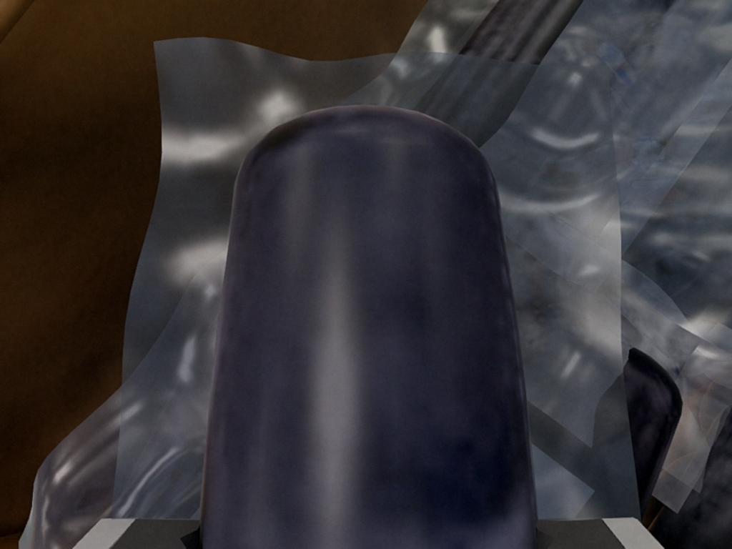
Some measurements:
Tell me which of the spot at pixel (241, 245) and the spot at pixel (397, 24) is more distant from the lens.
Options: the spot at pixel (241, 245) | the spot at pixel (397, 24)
the spot at pixel (397, 24)
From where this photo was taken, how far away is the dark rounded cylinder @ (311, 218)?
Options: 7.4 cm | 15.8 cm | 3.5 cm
7.4 cm
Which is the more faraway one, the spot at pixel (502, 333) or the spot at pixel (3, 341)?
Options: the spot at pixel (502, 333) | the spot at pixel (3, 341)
the spot at pixel (3, 341)
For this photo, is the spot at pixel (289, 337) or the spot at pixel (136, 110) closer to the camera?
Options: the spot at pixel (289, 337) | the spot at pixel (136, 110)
the spot at pixel (289, 337)
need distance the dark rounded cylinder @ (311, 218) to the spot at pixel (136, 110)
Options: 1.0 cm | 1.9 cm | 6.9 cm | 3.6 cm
6.9 cm
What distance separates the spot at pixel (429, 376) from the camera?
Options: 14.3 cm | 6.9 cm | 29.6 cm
6.9 cm
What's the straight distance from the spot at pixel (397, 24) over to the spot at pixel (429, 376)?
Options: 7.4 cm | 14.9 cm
14.9 cm
